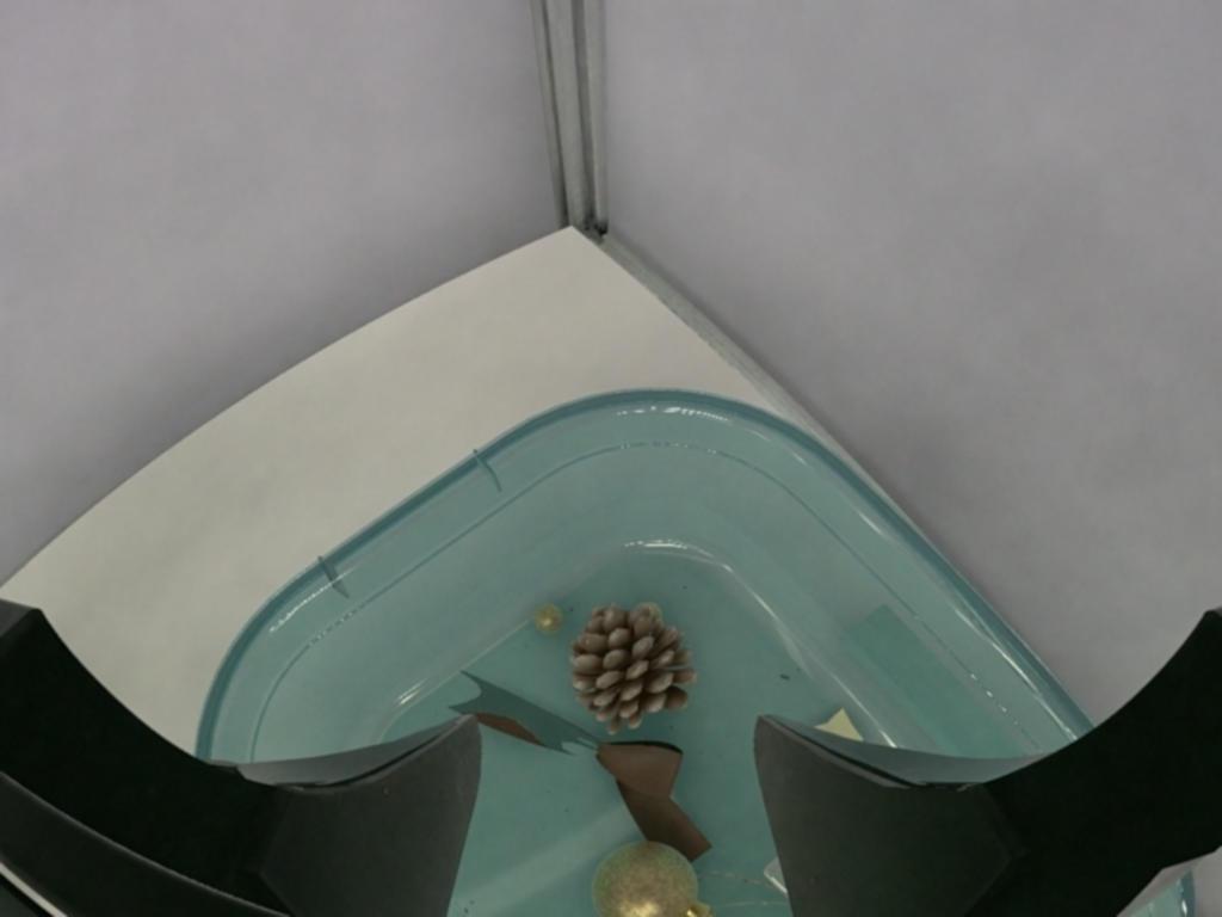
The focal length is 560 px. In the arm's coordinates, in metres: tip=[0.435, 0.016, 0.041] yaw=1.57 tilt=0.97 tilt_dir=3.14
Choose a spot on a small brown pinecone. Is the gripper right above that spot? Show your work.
Small brown pinecone: at (633, 683)
Spot straight below the gripper: (616, 736)
Error right in the picture ≈ 0.006 m
Error up in the picture ≈ 0.019 m
Picture right, in the arm's axes = (cos(yaw), sin(yaw)) = (cos(1.57), sin(1.57)) = (0.001, 1.000)
Picture up, in the arm's axes = (-sin(yaw), cos(yaw)) = (-1.000, 0.001)
Move = error right × picture right + error up × picture up = 0.006 × (0.001, 1.000) + 0.019 × (-1.000, 0.001) = (-0.019, 0.006) m
Goal = tip + move = (0.435, 0.016) + (-0.019, 0.006) = (0.416, 0.022) m
Length of the move = √((-0.019)² + 0.006²) = 0.01992 m
Lined up (within 0.02 m)? 0.01992 < 0.02, so yes
